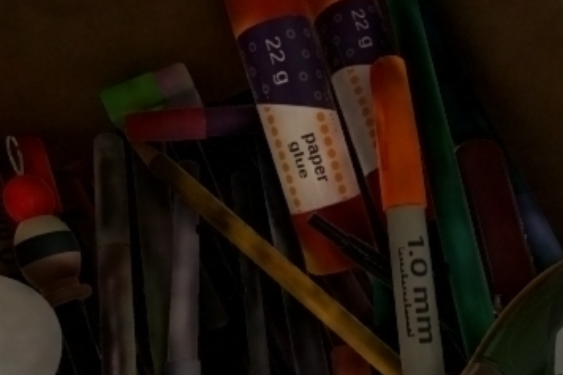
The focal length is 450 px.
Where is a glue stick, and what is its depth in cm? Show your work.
Location: (312, 113)
Endpoints: (253, 95), (325, 73)
Apparent size = √((325 - 253)² + (95 - 73)²) = 75 px
Physical size ≈ 2.5 cm
Depth = focal length · physical size / apparent size = 450 · 2.5 / 75 = 15.0 cm
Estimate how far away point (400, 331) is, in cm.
12.2
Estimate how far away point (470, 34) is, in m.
0.159
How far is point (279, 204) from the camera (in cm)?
15.4
